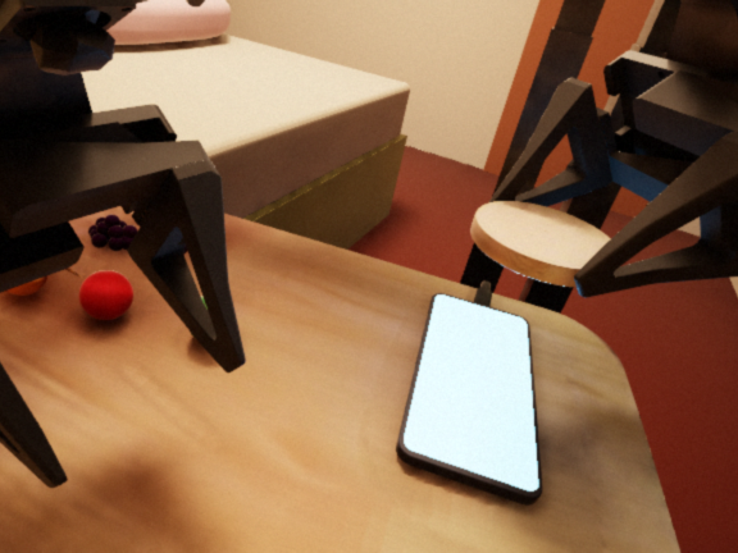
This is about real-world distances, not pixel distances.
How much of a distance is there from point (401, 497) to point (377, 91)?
1.555m

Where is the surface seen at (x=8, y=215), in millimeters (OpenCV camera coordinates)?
(-108, -18, 140)

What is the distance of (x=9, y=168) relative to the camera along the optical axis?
0.138 meters

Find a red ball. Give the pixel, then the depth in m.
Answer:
[104, 287], 0.276 m

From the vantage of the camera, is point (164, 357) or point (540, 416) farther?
point (540, 416)

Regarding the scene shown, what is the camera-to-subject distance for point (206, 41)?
1.829m

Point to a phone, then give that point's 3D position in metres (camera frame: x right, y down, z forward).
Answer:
(464, 405), at (0.054, 0.073, 0.279)

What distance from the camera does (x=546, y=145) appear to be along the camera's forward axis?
0.262m

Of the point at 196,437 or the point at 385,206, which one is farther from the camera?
the point at 385,206

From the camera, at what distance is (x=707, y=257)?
0.220 m

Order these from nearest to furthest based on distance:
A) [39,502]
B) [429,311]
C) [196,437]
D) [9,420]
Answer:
[9,420] < [39,502] < [196,437] < [429,311]

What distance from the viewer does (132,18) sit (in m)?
1.400

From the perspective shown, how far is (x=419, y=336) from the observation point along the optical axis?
34.1 centimetres

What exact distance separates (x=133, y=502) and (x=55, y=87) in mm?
166

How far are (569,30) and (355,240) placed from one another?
1.346 meters

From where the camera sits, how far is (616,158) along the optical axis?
27.9cm

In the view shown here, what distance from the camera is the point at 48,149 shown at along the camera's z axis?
0.488 feet

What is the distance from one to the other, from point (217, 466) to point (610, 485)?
20.4 cm

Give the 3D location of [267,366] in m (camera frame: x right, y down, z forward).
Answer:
(-0.061, 0.054, 0.286)
